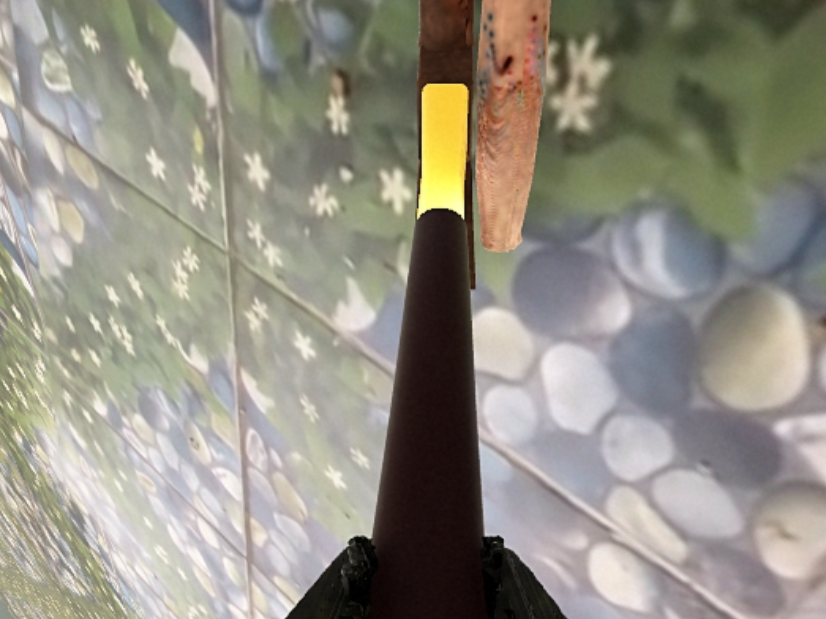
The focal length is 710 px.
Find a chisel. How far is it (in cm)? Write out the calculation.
Pixel: (503, 185)
Edge pixels: (477, 71), (546, 76)
Apparent span = √((546 − 477)² + (76 − 71)²) = 69 px
Real span ≈ 2.5 cm
Distance = focal length × real span / apparent span = 710 × 2.5 / 69 = 25.7 cm
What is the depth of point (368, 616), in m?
0.08
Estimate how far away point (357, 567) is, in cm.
7.8
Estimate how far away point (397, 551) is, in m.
0.09
